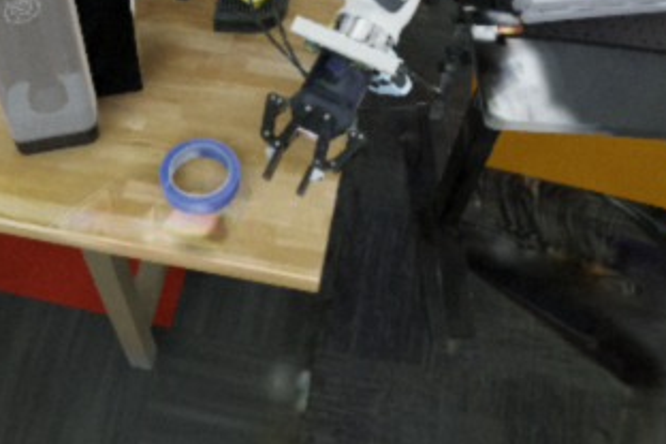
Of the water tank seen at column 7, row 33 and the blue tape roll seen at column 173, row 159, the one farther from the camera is the blue tape roll.
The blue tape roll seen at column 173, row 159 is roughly 10.2 centimeters across.
